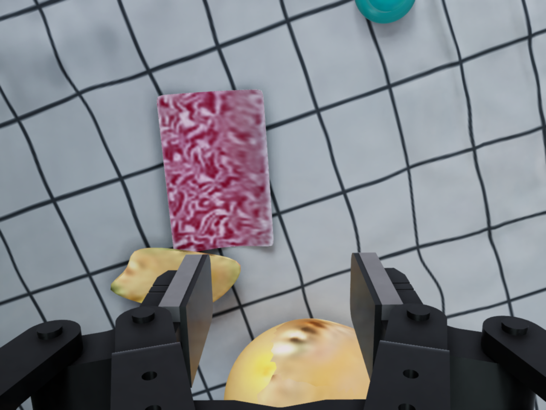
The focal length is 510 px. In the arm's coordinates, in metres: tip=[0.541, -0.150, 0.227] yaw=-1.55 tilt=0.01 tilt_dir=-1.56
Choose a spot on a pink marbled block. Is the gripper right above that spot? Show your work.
Pink marbled block: at (222, 206)
Where the gripper would land: (277, 185)
Error right in the picture ≈ -0.030 m
Error up in the picture ≈ -0.012 m
Picture right, in the arm's axes = (cos(yaw), sin(yaw)) = (cos(-1.55), sin(-1.55)) = (0.021, -1.000)
Picture up, in the arm's axes = (-sin(yaw), cos(yaw)) = (1.000, 0.021)
Move = error right · picture right + error up · picture up = -0.030 · (0.021, -1.000) + (-0.012) · (1.000, 0.021) = (-0.013, 0.030) m
Target = tip + move = (0.541, -0.150) + (-0.013, 0.030) = (0.528, -0.120) m
Length of the move = √((-0.013)² + 0.030²) = 0.033 m
Lined up (within 0.02 m)? 0.033 ≥ 0.02, so no
